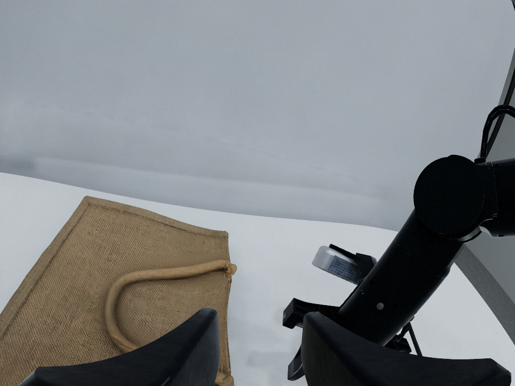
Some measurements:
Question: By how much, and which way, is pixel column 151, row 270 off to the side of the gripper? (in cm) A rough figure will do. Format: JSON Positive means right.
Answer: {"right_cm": -13}

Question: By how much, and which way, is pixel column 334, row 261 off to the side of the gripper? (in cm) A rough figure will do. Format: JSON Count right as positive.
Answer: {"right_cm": 8}

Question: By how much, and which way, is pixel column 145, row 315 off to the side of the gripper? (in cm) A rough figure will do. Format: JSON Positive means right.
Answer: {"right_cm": -13}

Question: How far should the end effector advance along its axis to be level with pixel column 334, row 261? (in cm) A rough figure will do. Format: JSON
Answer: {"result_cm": 16}

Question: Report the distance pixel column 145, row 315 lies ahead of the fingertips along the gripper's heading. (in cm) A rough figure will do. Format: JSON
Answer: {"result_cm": 15}

